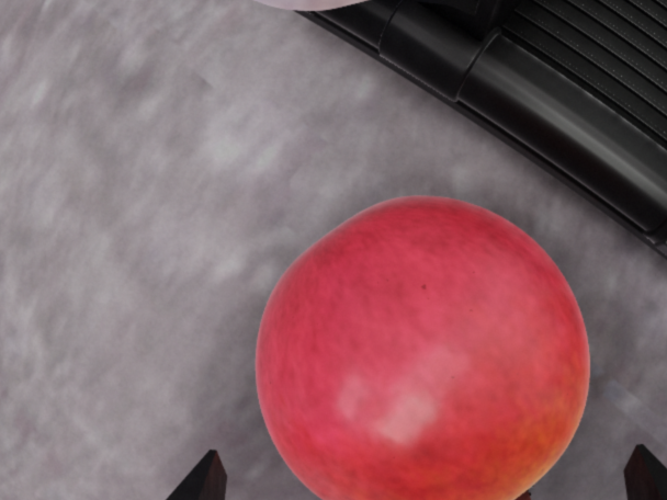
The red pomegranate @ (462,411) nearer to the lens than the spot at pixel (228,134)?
Yes
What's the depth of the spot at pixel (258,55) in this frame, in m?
Around 0.183 m
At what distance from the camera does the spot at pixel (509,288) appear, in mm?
Around 96 mm
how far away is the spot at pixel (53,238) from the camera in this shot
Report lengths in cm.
Around 18.7 cm
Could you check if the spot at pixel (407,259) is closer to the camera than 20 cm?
Yes
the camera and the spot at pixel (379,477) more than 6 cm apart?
Yes
